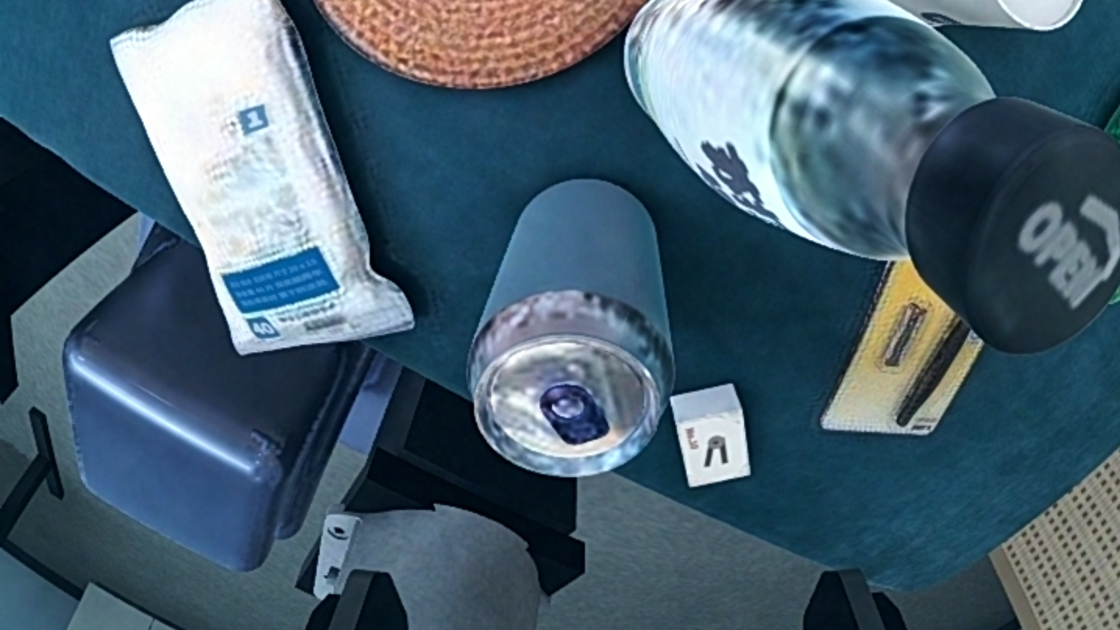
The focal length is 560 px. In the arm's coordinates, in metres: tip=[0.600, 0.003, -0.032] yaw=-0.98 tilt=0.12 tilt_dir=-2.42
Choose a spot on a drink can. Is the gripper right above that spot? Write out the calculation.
Drink can: at (587, 378)
Where the gripper would land: (600, 380)
Offset right in the picture ~ -0.003 m
Offset up in the picture ~ 0.001 m
Picture right, in the arm's axes = (cos(yaw), sin(yaw)) = (cos(-0.98), sin(-0.98)) = (0.557, -0.830)
Picture up, in the arm's axes = (-sin(yaw), cos(yaw)) = (0.830, 0.557)
Move = offset right * picture right + offset up * picture up = -0.003 * (0.557, -0.830) + 0.001 * (0.830, 0.557) = (-0.001, 0.003) m
Target = tip + move = (0.600, 0.003) + (-0.001, 0.003) = (0.599, 0.006) m
Distance to move = sqrt((-0.001)**2 + 0.003**2) = 0.003 m
Lined up (within 0.02 m)? 0.003 < 0.02, so yes
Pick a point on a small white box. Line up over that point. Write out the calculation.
Small white box: at (705, 445)
Where the gripper would land: (600, 380)
Offset right in the picture ~ 0.062 m
Offset up in the picture ~ -0.127 m
Picture right, in the arm's axes = (cos(yaw), sin(yaw)) = (cos(-0.98), sin(-0.98)) = (0.557, -0.830)
Picture up, in the arm's axes = (-sin(yaw), cos(yaw)) = (0.830, 0.557)
Move = offset right * picture right + offset up * picture up = 0.062 * (0.557, -0.830) + (-0.127) * (0.830, 0.557) = (-0.071, -0.122) m
Target = tip + move = (0.600, 0.003) + (-0.071, -0.122) = (0.529, -0.119) m
Distance to move = sqrt((-0.071)**2 + (-0.122)**2) = 0.141 m
Lined up to begin with (within 0.02 m)? 0.141 >= 0.02, so no
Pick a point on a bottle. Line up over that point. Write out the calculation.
Bottle: at (877, 84)
Where the gripper would land: (600, 380)
Offset right in the picture ~ 0.039 m
Offset up in the picture ~ 0.093 m
Picture right, in the arm's axes = (cos(yaw), sin(yaw)) = (cos(-0.98), sin(-0.98)) = (0.557, -0.830)
Picture up, in the arm's axes = (-sin(yaw), cos(yaw)) = (0.830, 0.557)
Move = offset right * picture right + offset up * picture up = 0.039 * (0.557, -0.830) + 0.093 * (0.830, 0.557) = (0.099, 0.019) m
Target = tip + move = (0.600, 0.003) + (0.099, 0.019) = (0.699, 0.022) m
Distance to move = sqrt(0.099**2 + 0.019**2) = 0.101 m
Lined up to begin with (within 0.02 m)? 0.101 >= 0.02, so no
